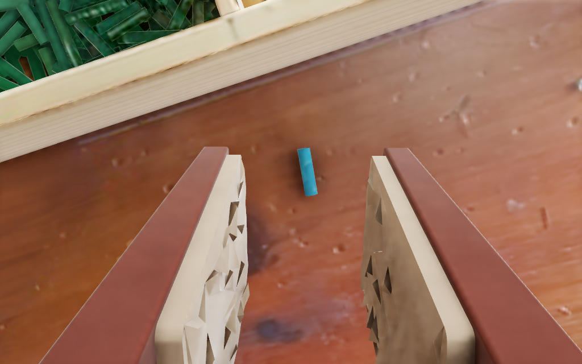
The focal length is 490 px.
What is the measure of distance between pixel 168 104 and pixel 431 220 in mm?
110

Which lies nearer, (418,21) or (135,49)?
(135,49)

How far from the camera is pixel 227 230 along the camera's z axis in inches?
2.06

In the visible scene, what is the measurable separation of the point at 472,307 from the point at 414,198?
1.9 cm

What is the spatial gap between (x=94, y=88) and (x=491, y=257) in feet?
0.239

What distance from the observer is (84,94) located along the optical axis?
3.44 inches

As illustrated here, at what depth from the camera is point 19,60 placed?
0.437 ft

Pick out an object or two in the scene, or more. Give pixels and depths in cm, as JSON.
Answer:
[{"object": "blue stick", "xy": [305, 159], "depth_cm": 14.6}]

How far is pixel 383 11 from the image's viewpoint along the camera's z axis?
102mm

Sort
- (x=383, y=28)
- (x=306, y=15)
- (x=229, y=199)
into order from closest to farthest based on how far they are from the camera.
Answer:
(x=229, y=199) < (x=306, y=15) < (x=383, y=28)

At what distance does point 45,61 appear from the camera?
12.5 cm

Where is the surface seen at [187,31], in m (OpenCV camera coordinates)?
(-0.018, -0.026, 0.086)

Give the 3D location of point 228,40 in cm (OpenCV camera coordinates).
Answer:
(-1.1, -2.5, 8.6)

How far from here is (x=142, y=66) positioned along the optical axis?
8.7cm

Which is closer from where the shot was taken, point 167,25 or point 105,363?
point 105,363

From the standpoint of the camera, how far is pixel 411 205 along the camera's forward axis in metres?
0.053

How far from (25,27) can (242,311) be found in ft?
0.334

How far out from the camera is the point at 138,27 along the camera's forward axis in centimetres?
13.0
